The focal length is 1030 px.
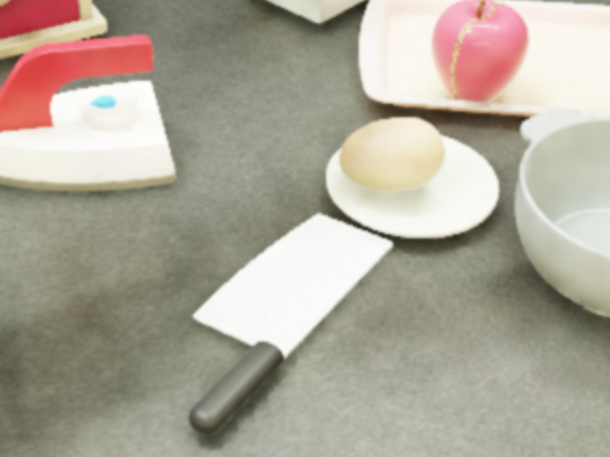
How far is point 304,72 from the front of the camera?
709 millimetres

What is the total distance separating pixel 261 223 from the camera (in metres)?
0.58

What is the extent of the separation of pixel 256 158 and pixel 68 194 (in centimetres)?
11.5

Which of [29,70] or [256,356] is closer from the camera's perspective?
[256,356]

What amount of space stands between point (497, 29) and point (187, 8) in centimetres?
24.7

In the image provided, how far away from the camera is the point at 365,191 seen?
603 millimetres

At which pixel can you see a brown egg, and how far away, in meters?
[376,144], 0.578 meters

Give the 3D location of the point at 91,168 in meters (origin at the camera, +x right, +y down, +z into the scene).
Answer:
(-0.123, -0.035, 0.591)

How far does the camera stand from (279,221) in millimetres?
585

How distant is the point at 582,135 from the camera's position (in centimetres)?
57.9

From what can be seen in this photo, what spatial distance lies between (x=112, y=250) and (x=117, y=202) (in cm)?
4.2

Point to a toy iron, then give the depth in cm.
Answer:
(98,135), 59.7 cm

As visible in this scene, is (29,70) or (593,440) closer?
(593,440)

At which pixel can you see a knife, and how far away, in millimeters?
(269, 312), 521 millimeters

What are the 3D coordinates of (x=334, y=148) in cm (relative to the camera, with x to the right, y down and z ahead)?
(1.8, -4.9, 64.2)

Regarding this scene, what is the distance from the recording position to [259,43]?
0.74 meters

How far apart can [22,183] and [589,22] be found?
1.394 feet

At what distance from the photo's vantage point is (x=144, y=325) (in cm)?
51.8

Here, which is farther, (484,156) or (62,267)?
(484,156)

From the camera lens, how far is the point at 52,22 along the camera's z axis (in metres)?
0.72
